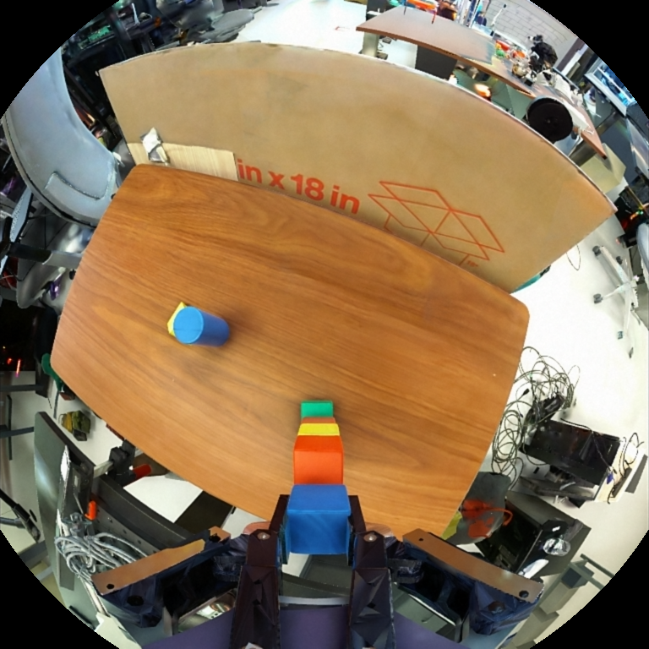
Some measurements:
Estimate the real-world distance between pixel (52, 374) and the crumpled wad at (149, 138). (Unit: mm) 1527 mm
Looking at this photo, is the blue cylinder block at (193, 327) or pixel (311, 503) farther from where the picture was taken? the blue cylinder block at (193, 327)
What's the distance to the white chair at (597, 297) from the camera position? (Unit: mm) 995 mm
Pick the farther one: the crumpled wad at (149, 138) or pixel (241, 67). the crumpled wad at (149, 138)
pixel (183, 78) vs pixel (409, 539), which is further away pixel (183, 78)
